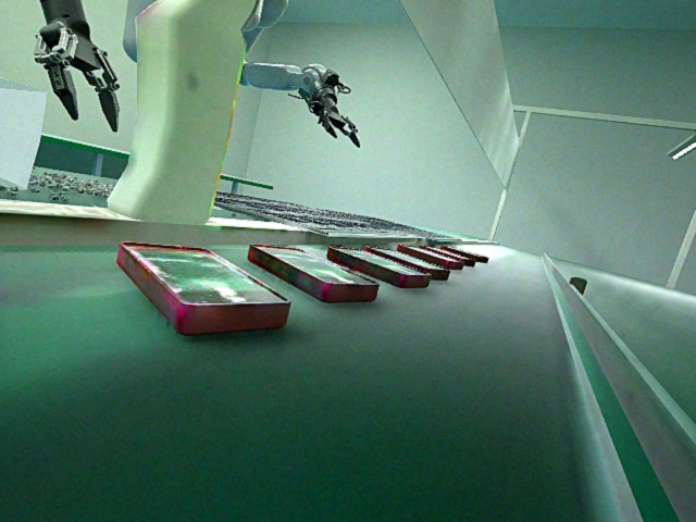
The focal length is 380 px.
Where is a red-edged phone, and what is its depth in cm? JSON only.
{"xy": [174, 290], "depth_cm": 18.5}
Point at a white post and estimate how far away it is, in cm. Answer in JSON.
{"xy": [197, 113], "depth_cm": 32.5}
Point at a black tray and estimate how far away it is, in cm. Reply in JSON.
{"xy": [363, 234], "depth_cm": 65.7}
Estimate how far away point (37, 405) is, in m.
0.109
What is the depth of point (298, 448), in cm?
11.7
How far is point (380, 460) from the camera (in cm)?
12.1
